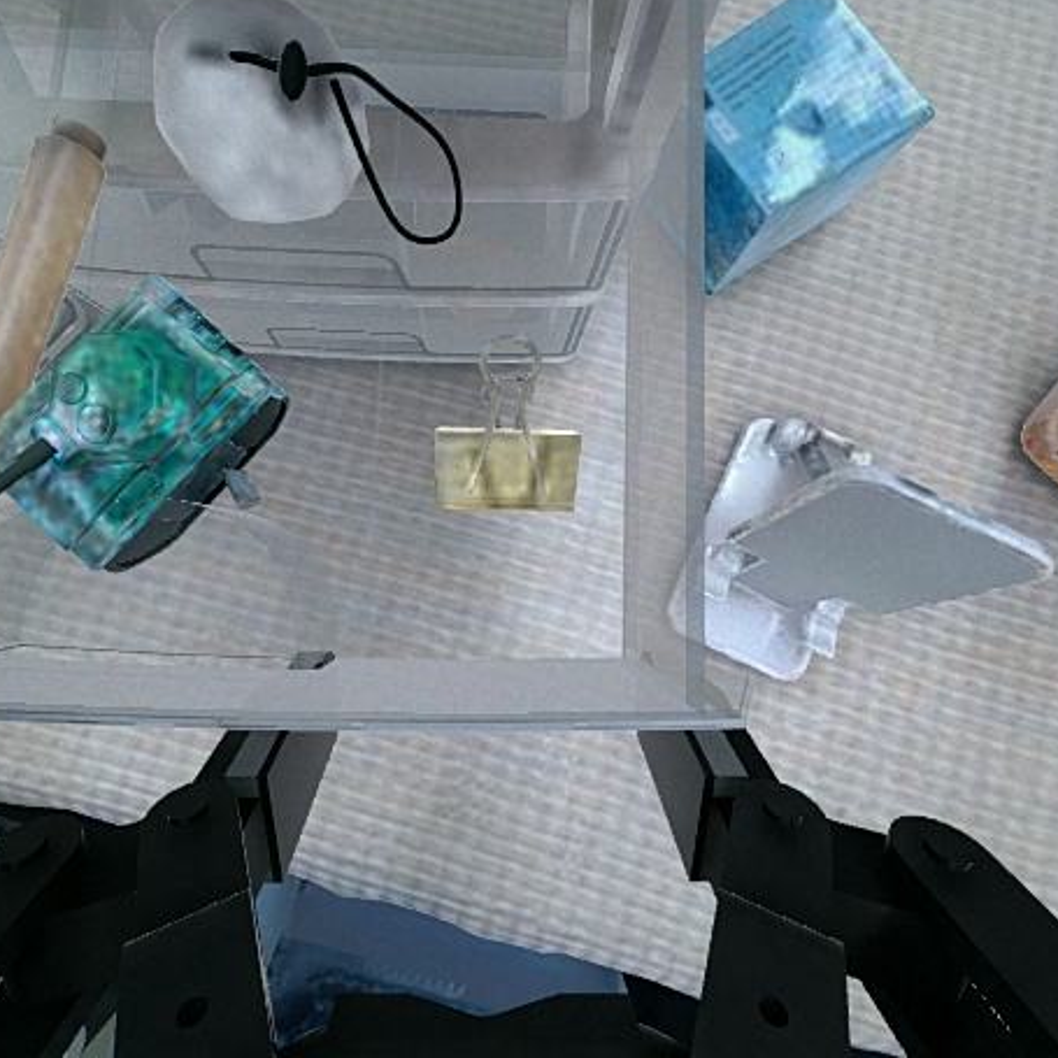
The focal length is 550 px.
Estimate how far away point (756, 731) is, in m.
0.25
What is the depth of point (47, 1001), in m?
0.07
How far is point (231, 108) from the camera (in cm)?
10.0
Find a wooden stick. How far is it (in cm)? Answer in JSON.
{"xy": [45, 194], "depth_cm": 12.0}
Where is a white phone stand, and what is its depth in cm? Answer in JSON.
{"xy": [784, 508], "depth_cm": 18.1}
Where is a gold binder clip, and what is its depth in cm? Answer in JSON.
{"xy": [503, 463], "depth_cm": 11.9}
